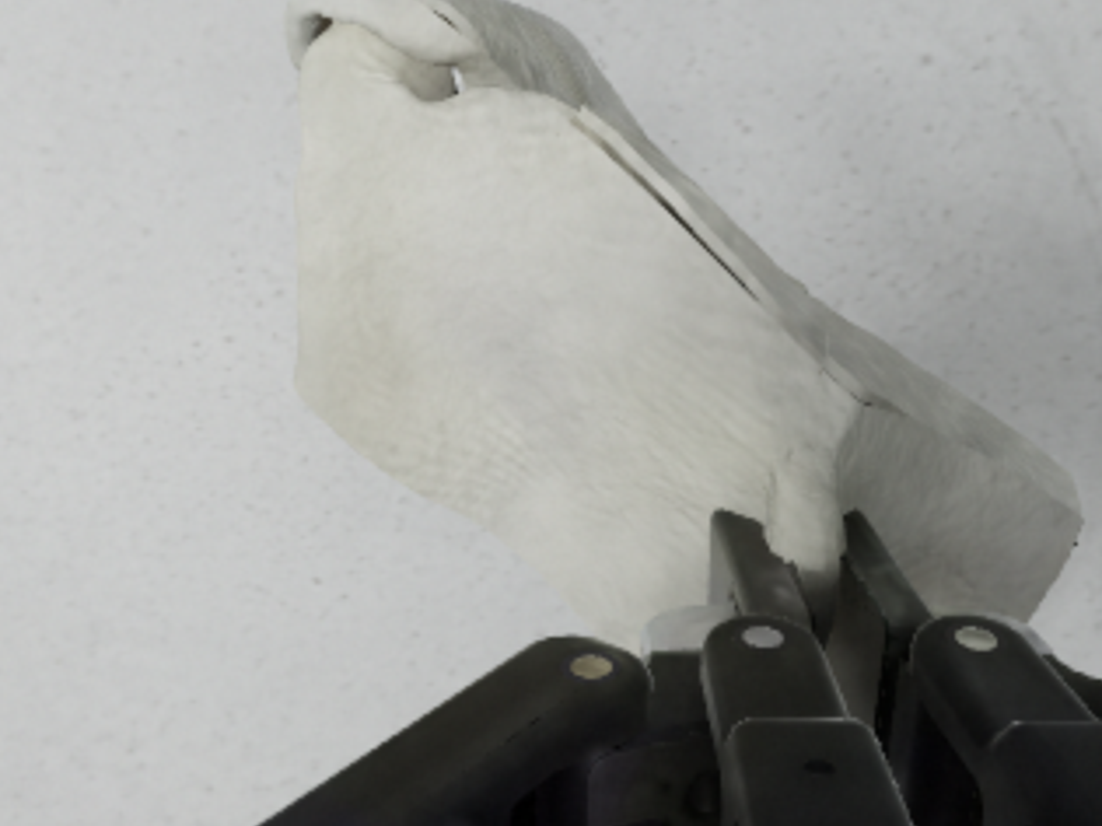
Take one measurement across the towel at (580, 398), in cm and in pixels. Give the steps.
Physical size ≈ 6.0 cm
Edges: (472, 520), (735, 224)
Size in pixels = √((735 - 472)² + (520 - 224)²) = 396 px
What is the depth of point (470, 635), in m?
0.385
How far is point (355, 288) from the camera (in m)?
0.180
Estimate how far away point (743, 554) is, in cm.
15.0
